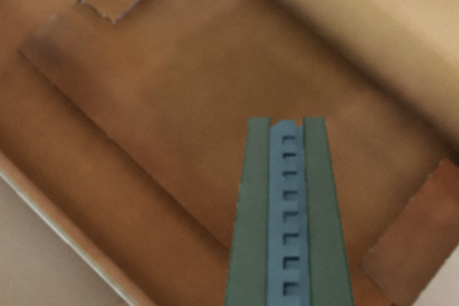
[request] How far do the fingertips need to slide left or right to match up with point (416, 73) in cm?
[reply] Best guess: 3.5 cm to the right.
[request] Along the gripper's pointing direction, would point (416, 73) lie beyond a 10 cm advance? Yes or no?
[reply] no
